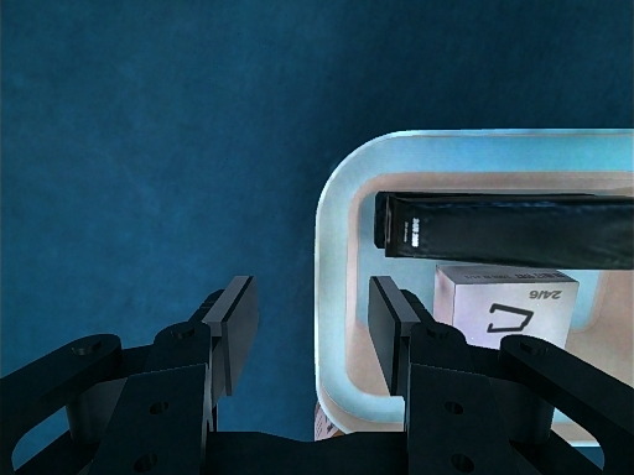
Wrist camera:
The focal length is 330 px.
The camera is separated from the black stapler at pixel <533, 231> by 13.0 cm.
The segment joining pixel <578, 297> and the black stapler at pixel <533, 231> has a length of 9.9 cm.
Pixel <578, 297> lies at roughly 19.2 cm from the camera.
Along the camera's viewing axis, pixel <378, 259> is 18.6 cm out.
The range from the camera to pixel <214, 412> is 7.8 cm.
Measured point to point, pixel <214, 412> and pixel <583, 314> are 21.7 cm apart.
